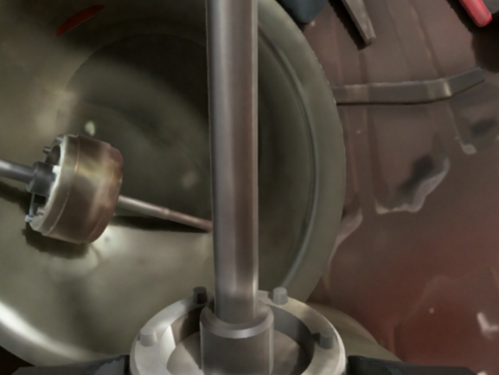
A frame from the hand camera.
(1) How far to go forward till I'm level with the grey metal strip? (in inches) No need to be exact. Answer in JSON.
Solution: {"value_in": 6}
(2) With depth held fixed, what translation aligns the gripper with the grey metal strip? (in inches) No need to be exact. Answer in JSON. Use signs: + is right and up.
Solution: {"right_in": 4, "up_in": 3}
